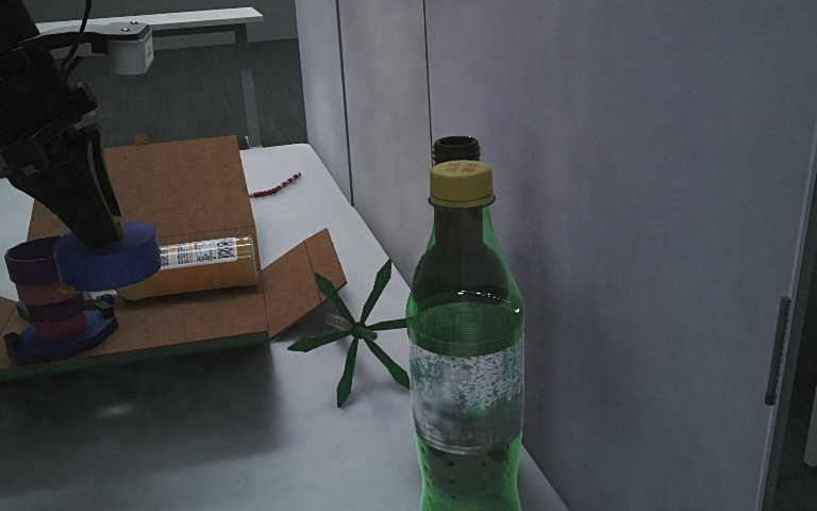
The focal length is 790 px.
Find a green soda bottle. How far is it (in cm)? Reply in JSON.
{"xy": [463, 367], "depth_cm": 39.0}
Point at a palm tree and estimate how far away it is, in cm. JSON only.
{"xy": [328, 292], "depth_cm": 63.0}
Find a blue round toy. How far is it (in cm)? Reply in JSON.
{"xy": [113, 272], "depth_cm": 54.8}
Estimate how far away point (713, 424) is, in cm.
35.4
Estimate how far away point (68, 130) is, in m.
0.559
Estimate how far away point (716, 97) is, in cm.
31.5
